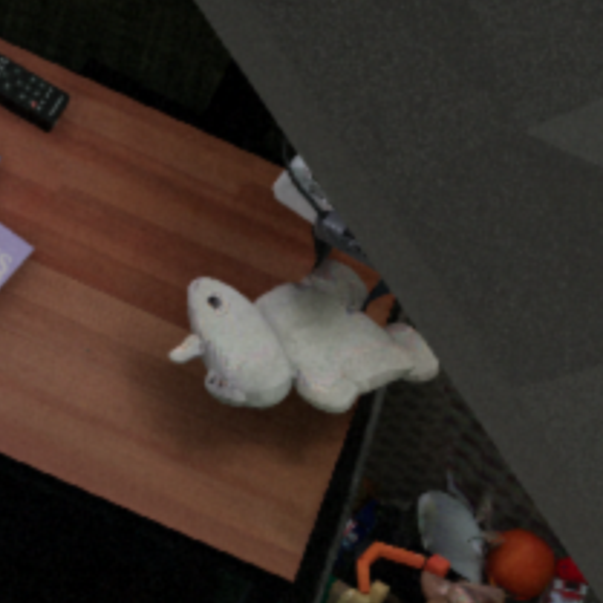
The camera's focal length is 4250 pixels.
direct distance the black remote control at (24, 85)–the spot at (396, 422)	0.62 m.
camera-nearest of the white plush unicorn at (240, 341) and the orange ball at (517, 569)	The white plush unicorn.
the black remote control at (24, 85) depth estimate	4.18 m.
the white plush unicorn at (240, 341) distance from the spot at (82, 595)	0.55 m.
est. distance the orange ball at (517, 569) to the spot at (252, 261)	0.58 m.
